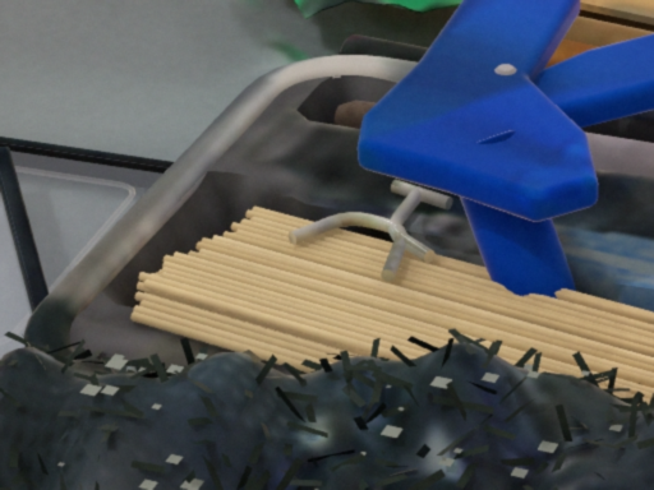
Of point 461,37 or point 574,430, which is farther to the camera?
point 461,37

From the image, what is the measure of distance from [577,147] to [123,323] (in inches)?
5.73

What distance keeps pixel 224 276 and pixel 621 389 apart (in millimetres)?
137

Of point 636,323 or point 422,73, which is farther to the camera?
point 422,73

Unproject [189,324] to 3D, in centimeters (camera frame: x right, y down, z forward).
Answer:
(-4.1, 2.4, 74.8)

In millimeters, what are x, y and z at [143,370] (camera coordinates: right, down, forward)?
(-49, 33, 674)

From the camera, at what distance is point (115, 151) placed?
3.017 ft

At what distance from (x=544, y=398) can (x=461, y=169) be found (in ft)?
0.323

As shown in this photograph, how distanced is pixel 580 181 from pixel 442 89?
72 millimetres

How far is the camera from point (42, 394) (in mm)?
677

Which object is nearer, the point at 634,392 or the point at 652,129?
the point at 634,392

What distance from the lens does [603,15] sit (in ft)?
3.256

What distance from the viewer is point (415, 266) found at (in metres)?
0.780

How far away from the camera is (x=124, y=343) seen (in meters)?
0.741

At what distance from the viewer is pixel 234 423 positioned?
2.165ft

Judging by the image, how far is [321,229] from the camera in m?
0.793

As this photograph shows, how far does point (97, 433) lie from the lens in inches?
25.72
